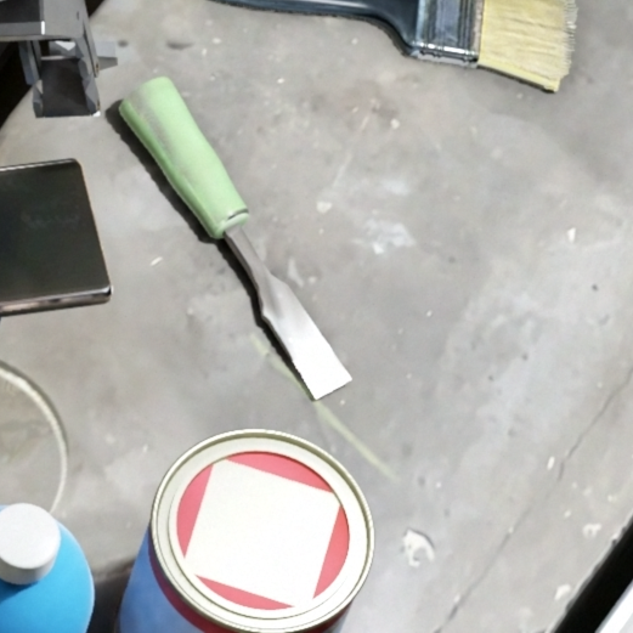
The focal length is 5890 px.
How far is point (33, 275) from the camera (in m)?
2.836
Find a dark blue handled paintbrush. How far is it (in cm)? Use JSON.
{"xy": [430, 24], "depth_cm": 310.6}
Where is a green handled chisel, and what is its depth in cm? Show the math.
Location: (305, 348)
Edges: (138, 86), (338, 386)
Span in the image = sqrt((338 - 138)^2 + (386 - 86)^2) = 361 px
Actual span: about 18.8 cm
Depth = focal length * actual span / span in the image = 5890 * 18.8 / 361 = 306.7 cm
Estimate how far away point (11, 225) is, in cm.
284.7
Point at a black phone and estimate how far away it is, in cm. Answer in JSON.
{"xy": [46, 233], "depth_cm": 284.8}
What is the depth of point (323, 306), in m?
3.027
